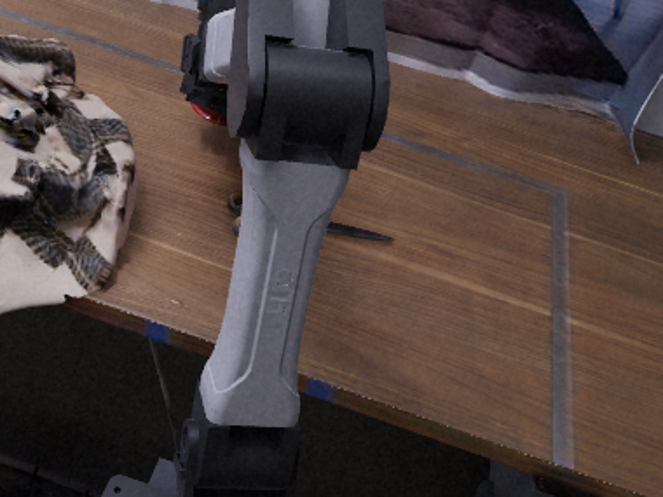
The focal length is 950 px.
What distance is pixel (524, 0) from the camera at?
1.39 meters
Camera distance of pixel (428, 35)?
1.43 meters
What is the depth value of pixel (567, 149)?
1.40 meters
Report the point-to-point distance between pixel (567, 149) and pixel (428, 35).
0.27 meters
Tell me the distance from the viewpoint to pixel (102, 299).
0.93 meters
